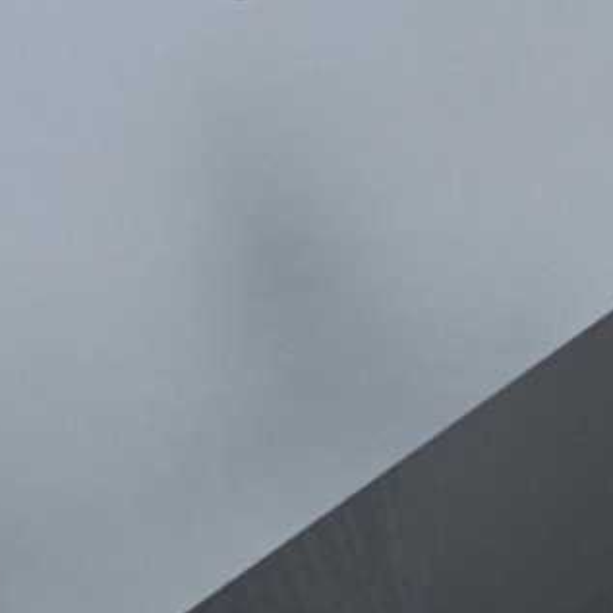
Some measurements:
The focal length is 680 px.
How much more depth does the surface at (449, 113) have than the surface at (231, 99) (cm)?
6.7
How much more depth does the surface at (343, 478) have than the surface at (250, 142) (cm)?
10.1
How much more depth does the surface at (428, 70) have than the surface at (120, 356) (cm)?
4.4
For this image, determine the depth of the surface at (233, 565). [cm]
36.8
